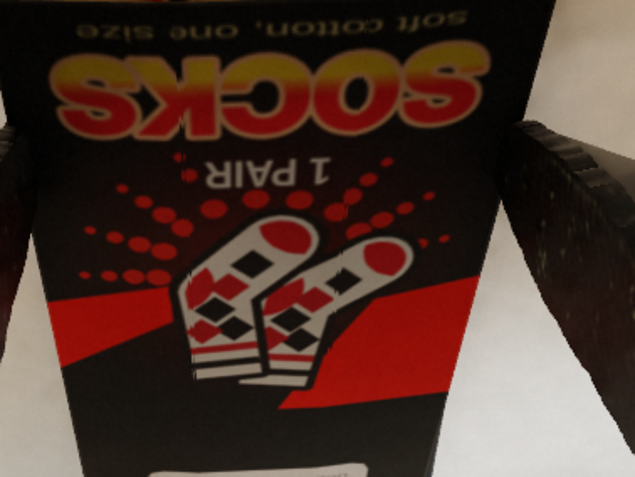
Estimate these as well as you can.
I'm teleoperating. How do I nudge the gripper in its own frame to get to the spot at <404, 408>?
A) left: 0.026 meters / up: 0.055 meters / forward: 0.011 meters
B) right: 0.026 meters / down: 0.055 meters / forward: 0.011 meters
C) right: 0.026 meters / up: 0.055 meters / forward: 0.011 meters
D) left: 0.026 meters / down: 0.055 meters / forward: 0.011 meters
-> B) right: 0.026 meters / down: 0.055 meters / forward: 0.011 meters
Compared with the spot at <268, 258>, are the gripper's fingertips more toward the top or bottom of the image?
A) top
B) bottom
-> A) top
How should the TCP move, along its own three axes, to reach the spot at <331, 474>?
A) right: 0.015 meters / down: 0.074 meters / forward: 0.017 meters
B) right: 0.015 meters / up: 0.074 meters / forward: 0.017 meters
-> A) right: 0.015 meters / down: 0.074 meters / forward: 0.017 meters
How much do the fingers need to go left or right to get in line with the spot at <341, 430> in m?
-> right: 0.016 meters
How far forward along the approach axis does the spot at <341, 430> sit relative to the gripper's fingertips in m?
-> 0.012 meters
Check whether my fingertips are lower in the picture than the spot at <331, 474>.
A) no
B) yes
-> A) no
